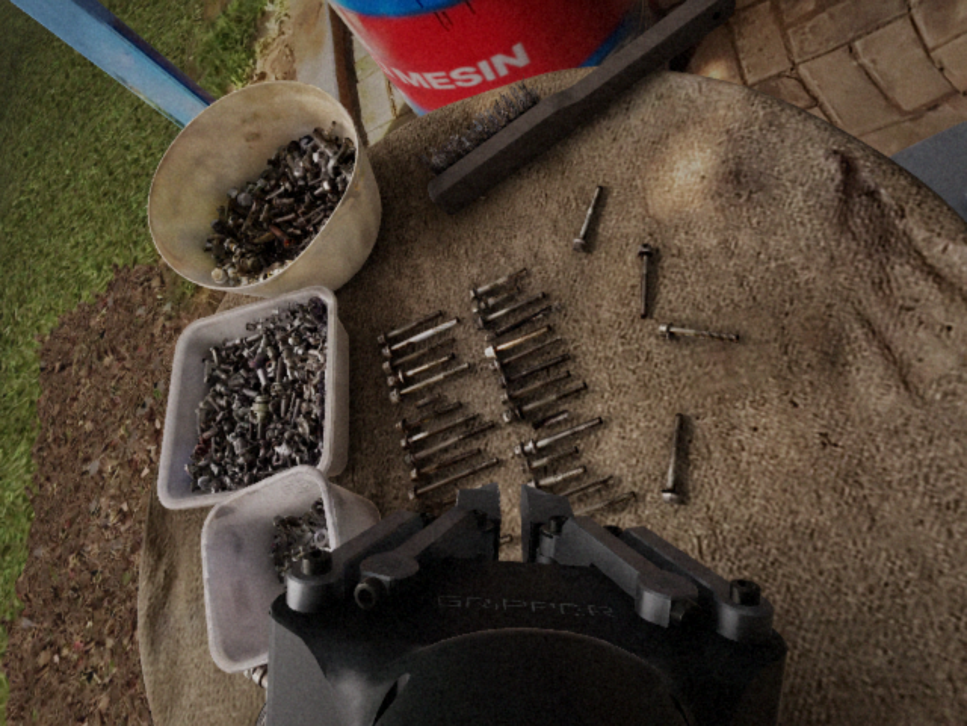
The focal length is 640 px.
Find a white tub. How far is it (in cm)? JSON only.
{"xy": [182, 218], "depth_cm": 49.5}
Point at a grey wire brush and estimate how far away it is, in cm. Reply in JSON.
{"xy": [612, 79], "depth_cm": 42.4}
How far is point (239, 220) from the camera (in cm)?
50.9
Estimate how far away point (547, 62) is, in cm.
118.2
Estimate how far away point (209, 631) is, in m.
0.373
